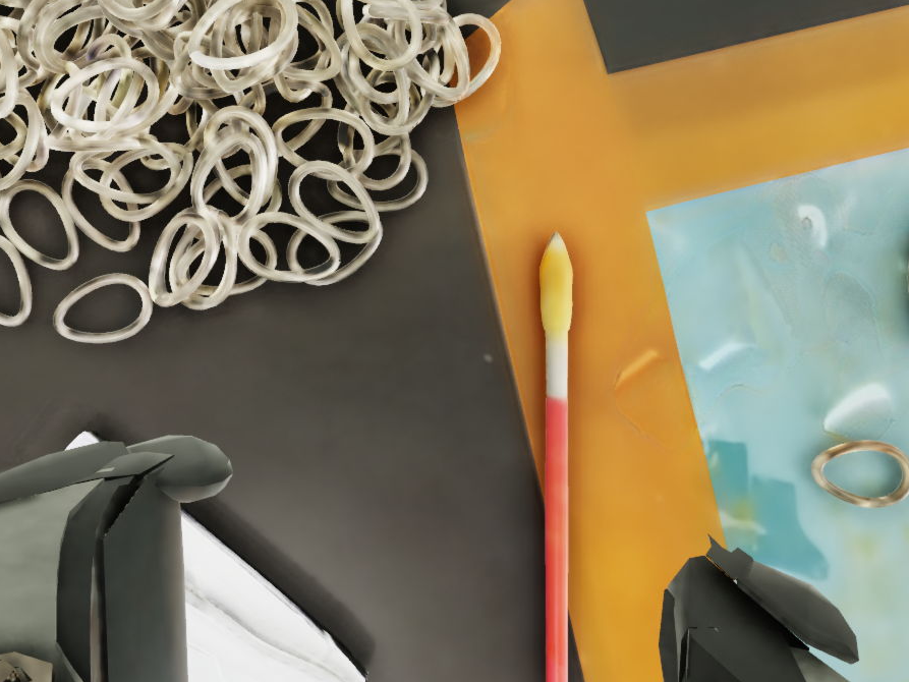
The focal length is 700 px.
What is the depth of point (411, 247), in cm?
21.2
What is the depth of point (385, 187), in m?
0.203
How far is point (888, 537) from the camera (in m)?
0.212
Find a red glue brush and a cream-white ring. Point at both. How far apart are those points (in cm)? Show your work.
Red glue brush: pixel (560, 315), depth: about 20.3 cm
Cream-white ring: pixel (78, 124), depth: about 19.2 cm
Difference in the image plane: about 14.5 cm
Depth difference = 20.3 - 19.2 = 1.1 cm
Distance = sqrt(difference in the image plane^2 + depth difference^2) = sqrt(14.5^2 + 1.1^2) = 14.5 cm
